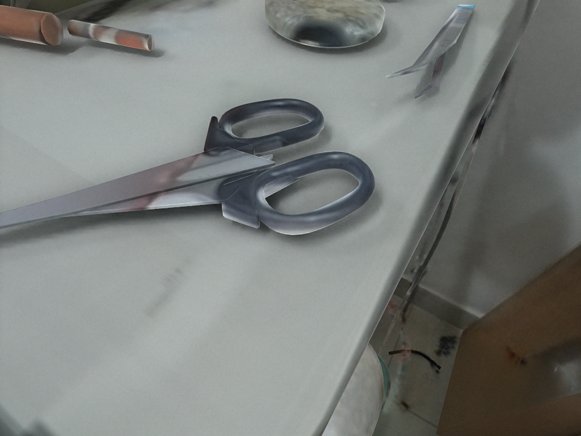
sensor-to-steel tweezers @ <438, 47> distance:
0.190 metres
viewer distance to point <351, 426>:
0.423 metres
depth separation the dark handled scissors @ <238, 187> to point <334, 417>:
0.304 metres
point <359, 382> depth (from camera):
0.456 metres
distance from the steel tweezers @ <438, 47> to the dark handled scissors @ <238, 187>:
0.143 metres
